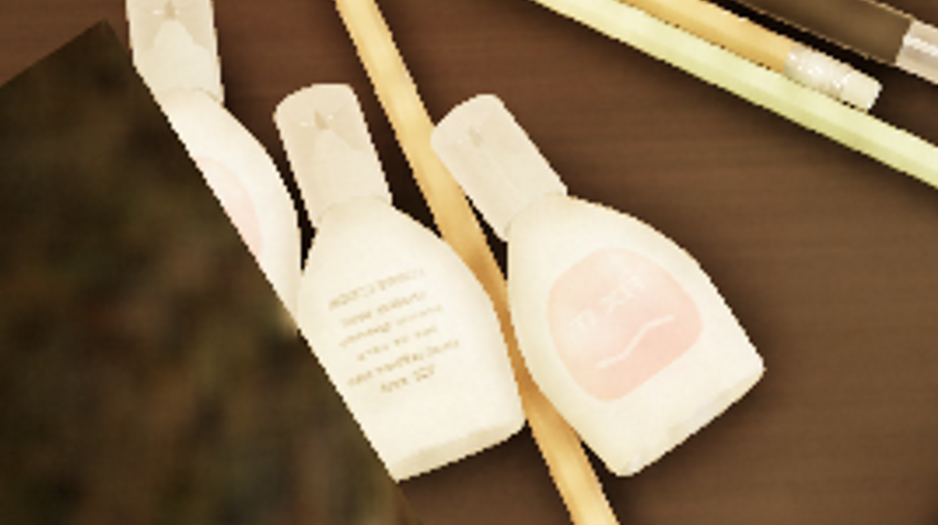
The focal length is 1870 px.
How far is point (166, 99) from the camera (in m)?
0.369
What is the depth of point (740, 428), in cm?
36.8
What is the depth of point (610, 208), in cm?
38.1
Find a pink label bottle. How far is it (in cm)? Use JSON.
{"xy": [628, 393], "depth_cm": 35.0}
